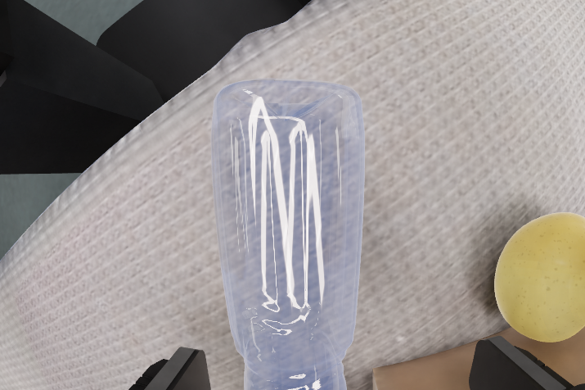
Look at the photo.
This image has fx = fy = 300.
Query: so is the yellow pear left of the tool tip or what
Result: no
Query: so is the clear bottle left of the tool tip or what
Result: yes
Query: so is pixel <134, 332> left of the tool tip or what
Result: yes
